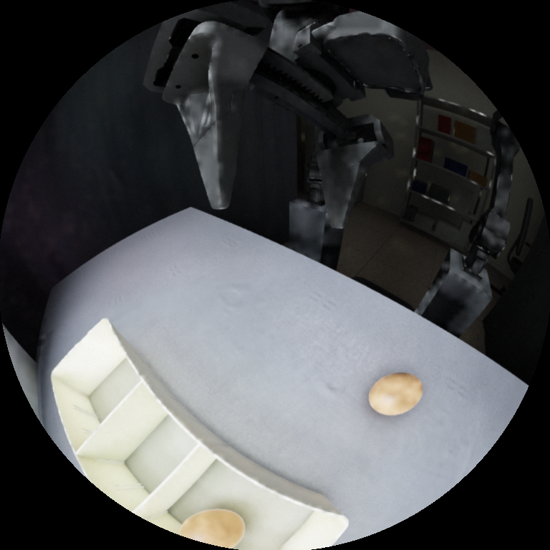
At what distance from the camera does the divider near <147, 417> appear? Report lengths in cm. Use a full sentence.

The scene depth at the divider near <147, 417> is 11.5 cm.

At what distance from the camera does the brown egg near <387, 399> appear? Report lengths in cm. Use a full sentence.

The scene depth at the brown egg near <387, 399> is 12.0 cm.

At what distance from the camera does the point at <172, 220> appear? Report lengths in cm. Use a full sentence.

The scene depth at the point at <172, 220> is 52.6 cm.

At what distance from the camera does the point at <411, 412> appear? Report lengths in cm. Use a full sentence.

The scene depth at the point at <411, 412> is 12.9 cm.

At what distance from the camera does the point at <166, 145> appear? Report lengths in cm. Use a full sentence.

The scene depth at the point at <166, 145> is 71.6 cm.

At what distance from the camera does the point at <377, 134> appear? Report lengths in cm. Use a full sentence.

The scene depth at the point at <377, 134> is 10.3 cm.

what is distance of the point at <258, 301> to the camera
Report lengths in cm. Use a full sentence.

Relative to the camera, the point at <258, 301> sits at a depth of 26.6 cm.

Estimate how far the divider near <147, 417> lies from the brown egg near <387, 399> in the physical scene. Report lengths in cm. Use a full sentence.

The distance from the brown egg near <387, 399> to the divider near <147, 417> is 21.8 cm.

